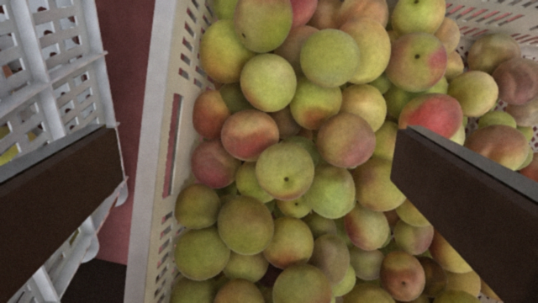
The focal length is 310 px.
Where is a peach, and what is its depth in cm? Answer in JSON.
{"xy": [275, 77], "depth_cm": 28.6}
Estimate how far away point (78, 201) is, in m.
0.064
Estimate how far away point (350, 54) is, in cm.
27.1
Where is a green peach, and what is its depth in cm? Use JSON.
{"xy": [320, 63], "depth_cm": 27.4}
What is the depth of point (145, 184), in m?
0.250
